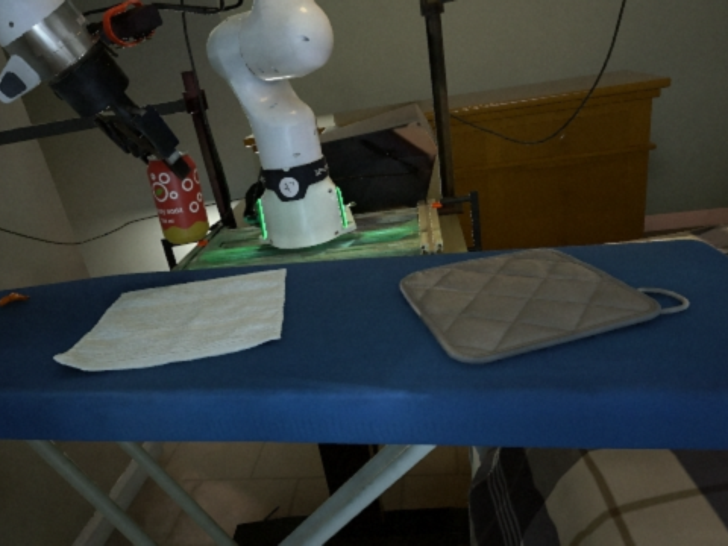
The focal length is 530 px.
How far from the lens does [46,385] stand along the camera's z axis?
1.722ft

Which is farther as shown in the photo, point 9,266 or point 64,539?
point 64,539

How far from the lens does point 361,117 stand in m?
2.468

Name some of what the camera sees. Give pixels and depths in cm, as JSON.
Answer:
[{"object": "white towel", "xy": [246, 313], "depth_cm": 61.6}, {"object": "red can", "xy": [173, 216], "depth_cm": 70.2}]

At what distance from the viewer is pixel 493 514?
72.2cm

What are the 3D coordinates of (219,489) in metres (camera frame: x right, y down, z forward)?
(-0.445, 0.663, 1.612)

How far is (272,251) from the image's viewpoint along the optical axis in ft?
3.302

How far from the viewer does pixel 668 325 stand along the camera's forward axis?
0.480m

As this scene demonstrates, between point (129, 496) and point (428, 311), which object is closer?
point (428, 311)

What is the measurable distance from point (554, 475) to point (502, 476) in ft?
0.399

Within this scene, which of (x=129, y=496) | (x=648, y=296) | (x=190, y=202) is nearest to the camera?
(x=648, y=296)

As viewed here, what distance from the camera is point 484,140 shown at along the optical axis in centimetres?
233.2

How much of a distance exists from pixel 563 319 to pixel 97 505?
68.1 cm

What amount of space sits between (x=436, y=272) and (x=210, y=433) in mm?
313

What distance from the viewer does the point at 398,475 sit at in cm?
65.6

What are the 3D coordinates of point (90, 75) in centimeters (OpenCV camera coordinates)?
(-30.6, -22.1, 58.4)

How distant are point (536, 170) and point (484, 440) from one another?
212.7 cm

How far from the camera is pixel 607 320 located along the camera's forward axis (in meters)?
0.487
